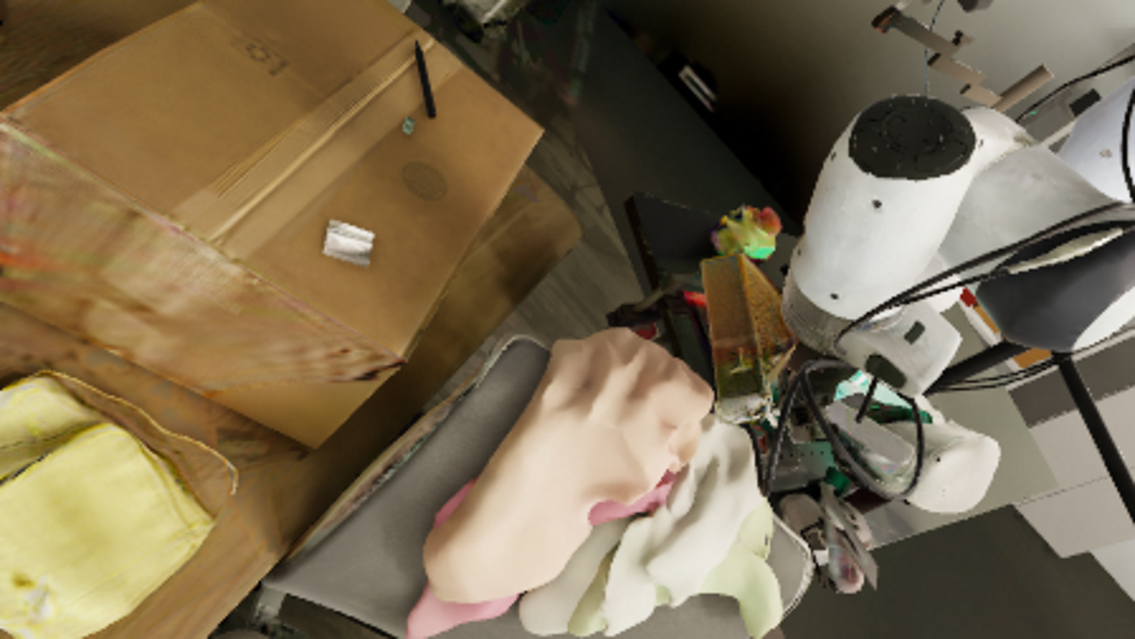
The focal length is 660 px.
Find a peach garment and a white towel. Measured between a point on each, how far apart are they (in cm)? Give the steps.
Peach garment: at (551, 470), depth ≈ 59.4 cm
White towel: at (685, 554), depth ≈ 61.1 cm
Difference across the image ≈ 14.7 cm
Depth difference = 61.1 − 59.4 = 1.7 cm
Distance = √(difference across the image² + depth difference²) = √(14.7² + 1.7²) = 14.8 cm
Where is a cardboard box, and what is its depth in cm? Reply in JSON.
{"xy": [153, 252], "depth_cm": 56.3}
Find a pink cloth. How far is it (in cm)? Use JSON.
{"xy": [426, 614], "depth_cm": 67.3}
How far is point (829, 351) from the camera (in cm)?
48.8
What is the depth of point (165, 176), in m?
0.55
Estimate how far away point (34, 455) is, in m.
0.59
